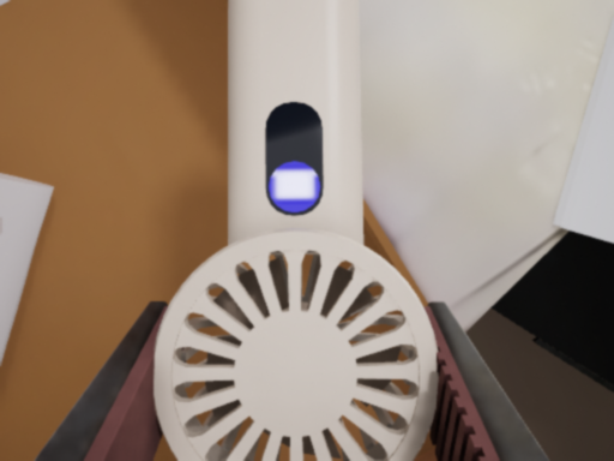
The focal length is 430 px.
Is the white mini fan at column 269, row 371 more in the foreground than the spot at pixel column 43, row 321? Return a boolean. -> True
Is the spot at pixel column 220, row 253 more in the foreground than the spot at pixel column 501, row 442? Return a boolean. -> False
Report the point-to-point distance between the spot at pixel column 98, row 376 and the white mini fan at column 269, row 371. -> Approx. 0.032 m.
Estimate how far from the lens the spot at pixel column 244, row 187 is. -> Approx. 0.098 m.
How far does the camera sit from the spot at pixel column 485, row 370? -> Approx. 0.083 m.
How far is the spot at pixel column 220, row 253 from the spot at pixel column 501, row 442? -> Approx. 0.060 m.
